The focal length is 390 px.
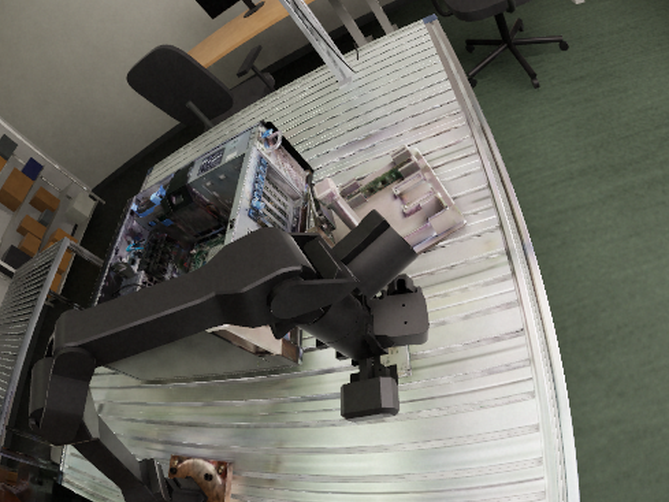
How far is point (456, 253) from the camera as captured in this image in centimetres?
54.6

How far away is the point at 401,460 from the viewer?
0.435 m

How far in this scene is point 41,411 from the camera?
0.842 feet

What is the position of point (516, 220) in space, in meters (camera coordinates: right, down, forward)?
(0.260, -0.041, 0.517)

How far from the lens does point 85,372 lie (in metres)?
0.263

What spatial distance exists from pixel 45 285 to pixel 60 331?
6.075 feet

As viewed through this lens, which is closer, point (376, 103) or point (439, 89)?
point (439, 89)

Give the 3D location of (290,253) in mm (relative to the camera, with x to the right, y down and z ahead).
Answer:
(-34, 2, 305)

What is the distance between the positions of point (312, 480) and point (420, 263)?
13.95 inches

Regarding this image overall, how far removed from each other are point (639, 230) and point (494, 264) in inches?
42.04

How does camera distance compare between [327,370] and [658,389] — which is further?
[658,389]

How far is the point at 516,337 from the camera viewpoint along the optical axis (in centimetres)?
44.0

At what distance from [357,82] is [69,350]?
88.6cm

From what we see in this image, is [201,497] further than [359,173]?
No

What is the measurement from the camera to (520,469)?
356mm

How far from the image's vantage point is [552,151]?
1.467 m

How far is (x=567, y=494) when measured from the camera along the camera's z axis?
1.027 feet
